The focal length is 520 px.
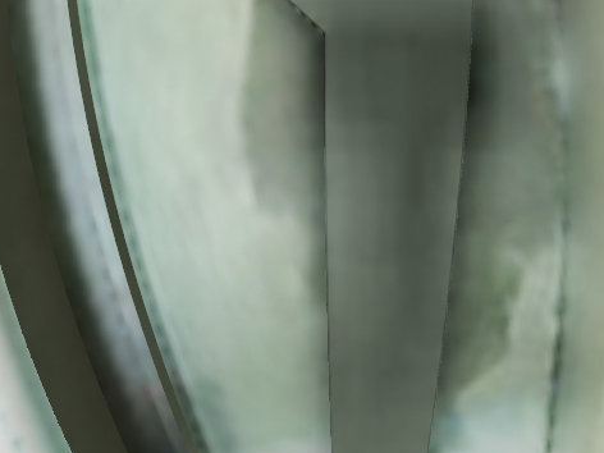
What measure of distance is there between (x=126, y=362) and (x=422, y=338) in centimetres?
6.8

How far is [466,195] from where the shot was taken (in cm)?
10.6

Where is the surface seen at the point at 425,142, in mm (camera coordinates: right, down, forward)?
(24, -17, 100)

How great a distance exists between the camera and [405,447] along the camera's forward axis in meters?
0.11

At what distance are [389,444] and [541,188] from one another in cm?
6.8

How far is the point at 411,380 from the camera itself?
0.11 meters

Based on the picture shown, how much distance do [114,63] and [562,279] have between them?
113 mm

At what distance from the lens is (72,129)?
0.352 feet

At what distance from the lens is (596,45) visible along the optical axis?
0.320ft

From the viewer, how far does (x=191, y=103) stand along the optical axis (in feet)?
0.36

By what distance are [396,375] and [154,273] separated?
5.9cm

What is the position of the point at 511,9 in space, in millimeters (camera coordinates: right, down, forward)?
(44, -48, 99)

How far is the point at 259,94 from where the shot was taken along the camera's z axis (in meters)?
0.11

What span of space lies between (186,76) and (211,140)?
15 millimetres

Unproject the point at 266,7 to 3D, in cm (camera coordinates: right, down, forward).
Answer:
(-0.8, -4.7, 10.4)

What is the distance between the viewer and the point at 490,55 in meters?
0.10

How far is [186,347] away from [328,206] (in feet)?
0.16

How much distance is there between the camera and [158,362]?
11.5 centimetres
